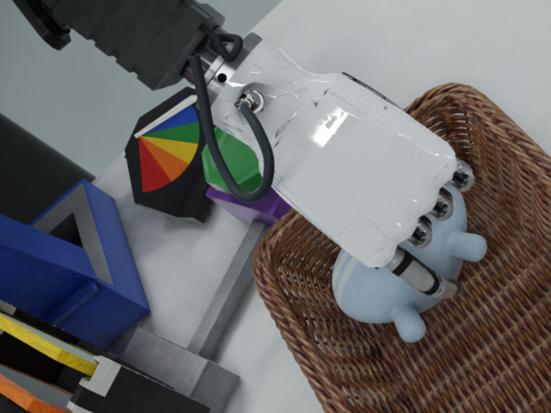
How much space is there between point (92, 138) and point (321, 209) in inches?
75.03

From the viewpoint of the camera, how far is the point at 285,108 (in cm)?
48.8

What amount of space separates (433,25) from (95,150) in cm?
167.2

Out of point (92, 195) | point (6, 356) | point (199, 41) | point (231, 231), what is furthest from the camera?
point (92, 195)

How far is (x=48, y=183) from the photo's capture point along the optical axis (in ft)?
3.492

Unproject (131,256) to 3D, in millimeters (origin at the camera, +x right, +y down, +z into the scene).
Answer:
(-125, 44, 804)

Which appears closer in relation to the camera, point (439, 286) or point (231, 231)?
point (439, 286)

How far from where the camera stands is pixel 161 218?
810mm

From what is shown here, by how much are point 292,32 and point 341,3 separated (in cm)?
5.2

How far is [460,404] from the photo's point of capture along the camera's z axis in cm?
55.7

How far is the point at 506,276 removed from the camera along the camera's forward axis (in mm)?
578

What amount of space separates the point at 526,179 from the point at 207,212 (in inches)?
11.68

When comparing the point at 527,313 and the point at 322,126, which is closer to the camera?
the point at 322,126

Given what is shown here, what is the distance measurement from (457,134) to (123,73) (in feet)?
6.113

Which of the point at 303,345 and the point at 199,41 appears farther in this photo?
the point at 303,345

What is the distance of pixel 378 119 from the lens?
0.485m

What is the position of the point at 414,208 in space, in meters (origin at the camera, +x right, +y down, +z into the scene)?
(0.074, 0.001, 0.492)

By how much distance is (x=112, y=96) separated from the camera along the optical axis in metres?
2.366

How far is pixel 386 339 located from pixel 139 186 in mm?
285

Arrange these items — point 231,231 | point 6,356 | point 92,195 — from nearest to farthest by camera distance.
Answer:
1. point 6,356
2. point 231,231
3. point 92,195

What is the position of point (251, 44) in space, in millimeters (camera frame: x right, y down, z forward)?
(-13, -86, 486)

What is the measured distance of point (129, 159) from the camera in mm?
800

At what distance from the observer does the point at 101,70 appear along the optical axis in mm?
2451
